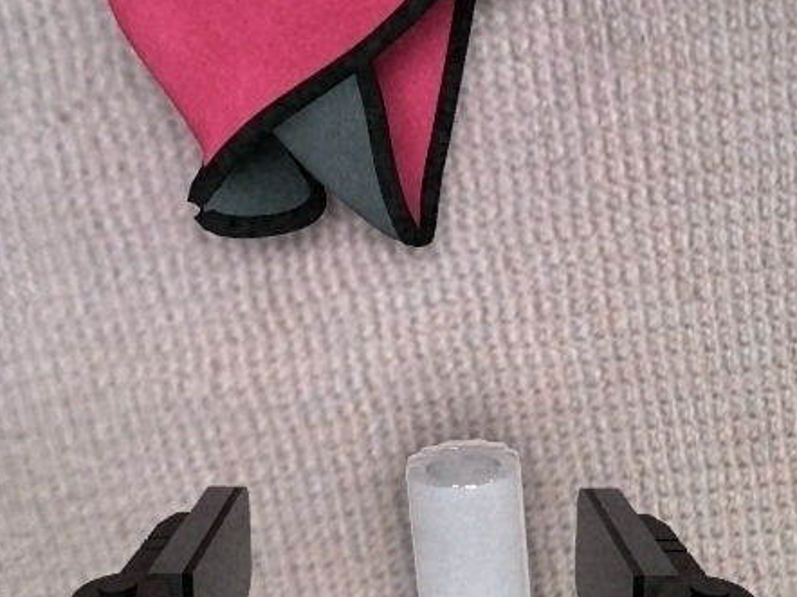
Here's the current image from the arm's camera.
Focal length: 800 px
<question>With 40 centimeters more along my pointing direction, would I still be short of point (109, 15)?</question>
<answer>No</answer>
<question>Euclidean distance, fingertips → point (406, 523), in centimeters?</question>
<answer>Point (406, 523) is 20.1 centimeters away.</answer>
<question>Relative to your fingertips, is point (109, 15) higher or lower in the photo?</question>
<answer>In the photo, point (109, 15) appears higher than the fingertips.</answer>
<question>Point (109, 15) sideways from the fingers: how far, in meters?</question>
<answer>Around 0.117 meters to the left.</answer>
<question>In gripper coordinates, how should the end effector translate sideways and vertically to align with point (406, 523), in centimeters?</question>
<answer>The gripper should go 0.3 centimeters to the left and 7.9 centimeters down.</answer>
